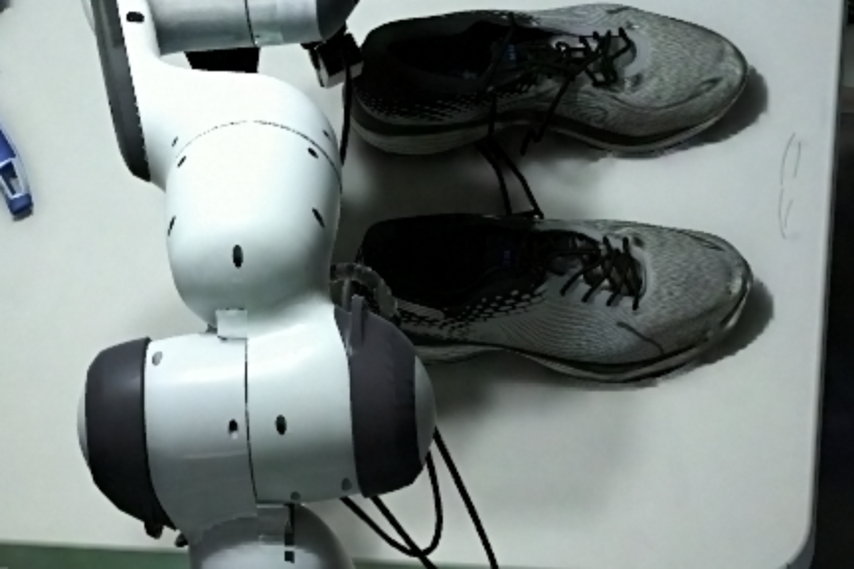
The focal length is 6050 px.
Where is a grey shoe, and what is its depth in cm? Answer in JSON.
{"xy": [566, 313], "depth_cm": 428.1}
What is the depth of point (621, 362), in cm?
431.2
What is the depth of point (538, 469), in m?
4.306
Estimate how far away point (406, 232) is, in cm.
428.7
